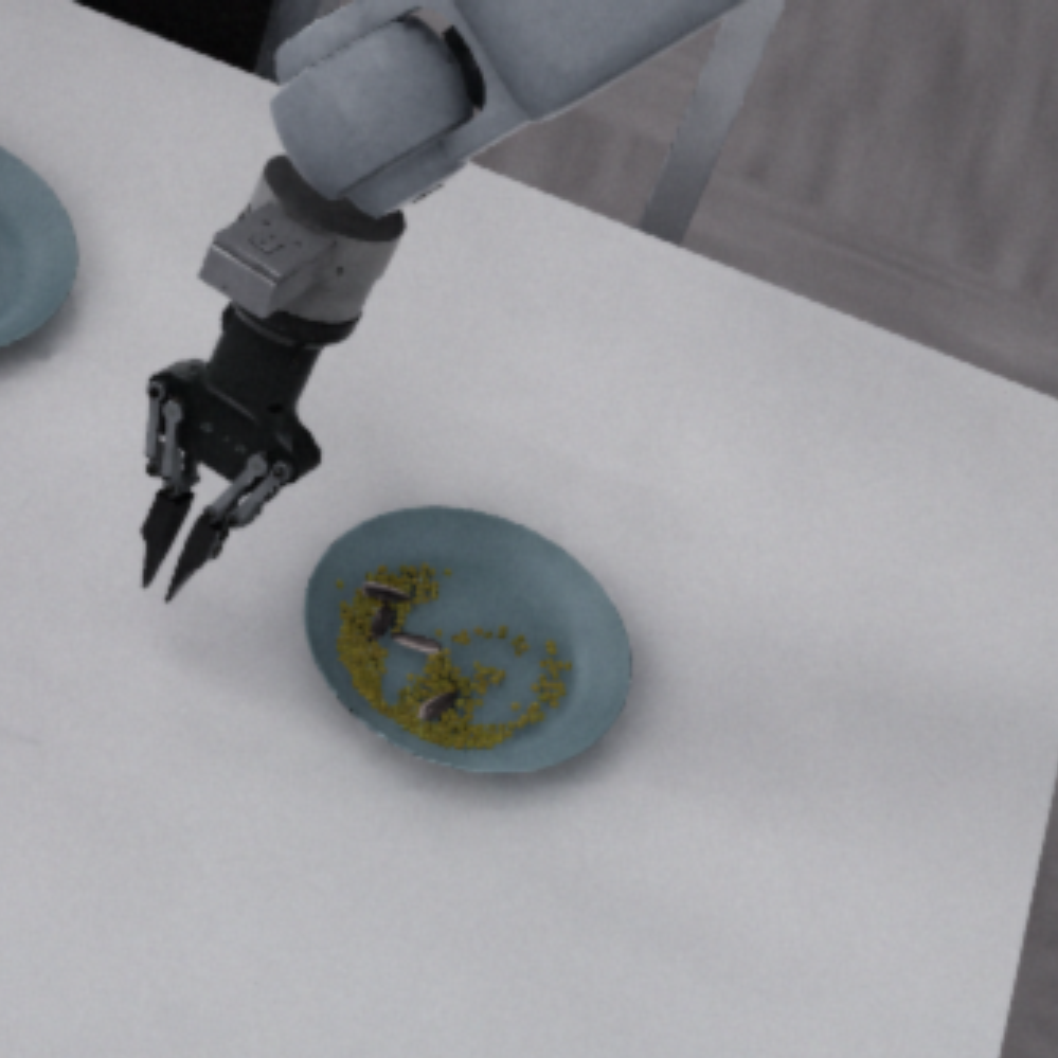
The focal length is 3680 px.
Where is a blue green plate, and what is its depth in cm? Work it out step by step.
Pixel: (535, 573)
Edge pixels: (318, 564), (619, 715)
Size in the image = sqrt((619 - 318)^2 + (715 - 564)^2) = 337 px
Physical size ≈ 18.3 cm
Depth = focal length * physical size / size in the image = 3680 * 18.3 / 337 = 199.8 cm
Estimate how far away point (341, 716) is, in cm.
197.0
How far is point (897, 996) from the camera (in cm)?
198.6
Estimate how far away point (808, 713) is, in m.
2.090
